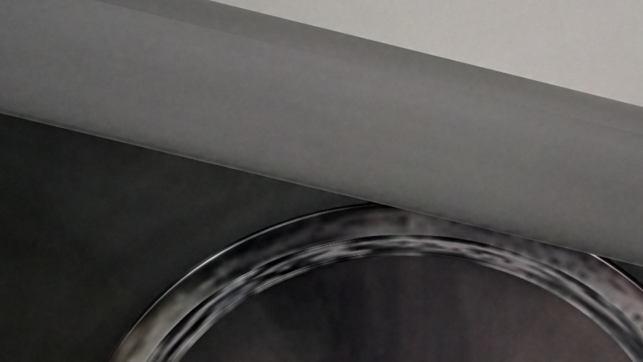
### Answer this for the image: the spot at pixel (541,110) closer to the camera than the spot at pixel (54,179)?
yes

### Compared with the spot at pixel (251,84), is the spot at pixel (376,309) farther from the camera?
yes

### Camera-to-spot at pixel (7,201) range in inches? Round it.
roughly 7 inches

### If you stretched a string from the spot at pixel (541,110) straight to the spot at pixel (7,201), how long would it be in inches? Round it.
roughly 4 inches

